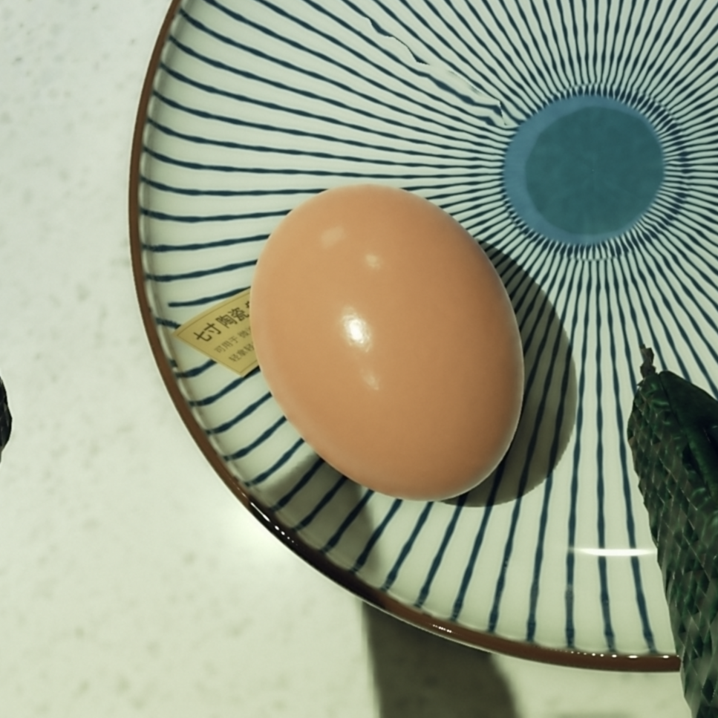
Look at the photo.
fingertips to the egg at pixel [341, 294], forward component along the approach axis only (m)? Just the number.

0.032

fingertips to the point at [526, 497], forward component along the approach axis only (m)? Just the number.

0.029

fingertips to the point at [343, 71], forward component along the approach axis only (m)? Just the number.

0.106

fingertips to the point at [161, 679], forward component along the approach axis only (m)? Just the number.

0.019

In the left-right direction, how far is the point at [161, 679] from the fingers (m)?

left: 0.035

